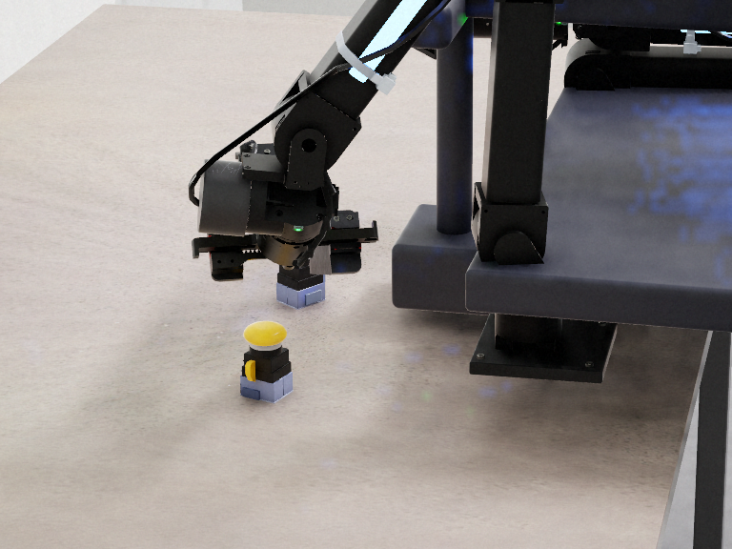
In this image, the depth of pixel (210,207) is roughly 2.45 metres.
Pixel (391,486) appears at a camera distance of 2.46 metres.
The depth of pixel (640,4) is 2.63 metres.
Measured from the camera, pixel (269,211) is 2.46 metres away.
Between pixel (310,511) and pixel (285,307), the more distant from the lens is pixel (285,307).
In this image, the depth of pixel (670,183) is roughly 2.67 metres.
